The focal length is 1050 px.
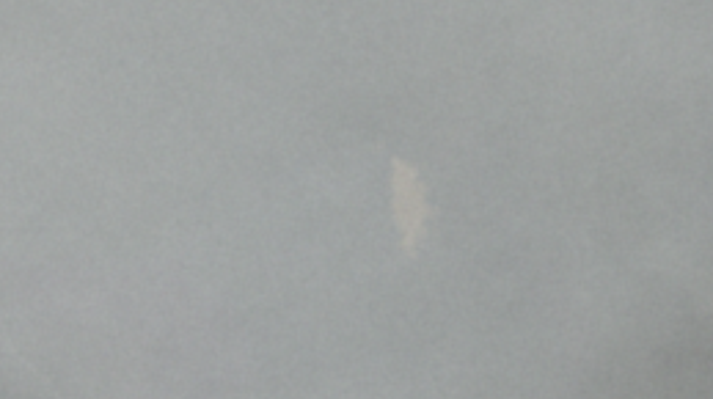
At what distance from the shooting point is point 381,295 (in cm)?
21.2

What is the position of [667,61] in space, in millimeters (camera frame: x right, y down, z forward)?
(62, -28, 206)

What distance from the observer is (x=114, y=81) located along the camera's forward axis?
0.613 feet

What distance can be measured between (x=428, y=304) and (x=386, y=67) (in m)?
0.051

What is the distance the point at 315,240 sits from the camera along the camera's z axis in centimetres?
20.5

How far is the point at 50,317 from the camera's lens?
7.86 inches

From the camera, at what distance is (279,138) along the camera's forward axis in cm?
19.6

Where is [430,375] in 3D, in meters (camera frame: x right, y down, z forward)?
(0.016, 0.037, 0.221)

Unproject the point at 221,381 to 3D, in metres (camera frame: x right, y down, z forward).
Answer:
(-0.026, 0.036, 0.211)

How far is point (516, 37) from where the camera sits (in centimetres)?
19.8

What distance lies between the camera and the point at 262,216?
201 mm

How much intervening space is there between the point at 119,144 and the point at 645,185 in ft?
0.342

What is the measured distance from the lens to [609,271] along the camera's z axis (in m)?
0.221

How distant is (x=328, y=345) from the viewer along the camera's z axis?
0.213 metres
